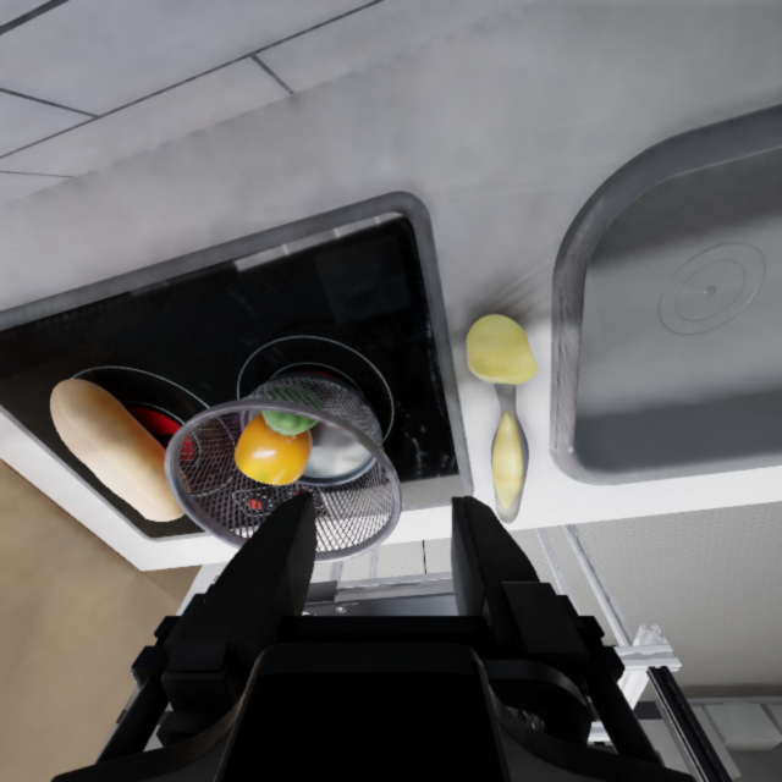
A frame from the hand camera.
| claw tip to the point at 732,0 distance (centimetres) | 19.9 |
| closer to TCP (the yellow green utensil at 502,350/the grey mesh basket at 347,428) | grey mesh basket |
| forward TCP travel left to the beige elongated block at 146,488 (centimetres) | 5.9 |
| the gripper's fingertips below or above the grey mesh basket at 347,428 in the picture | below |
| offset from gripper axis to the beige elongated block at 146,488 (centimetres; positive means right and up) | [-13.9, -3.2] |
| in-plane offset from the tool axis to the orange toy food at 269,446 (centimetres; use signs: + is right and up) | [-5.6, 0.4] |
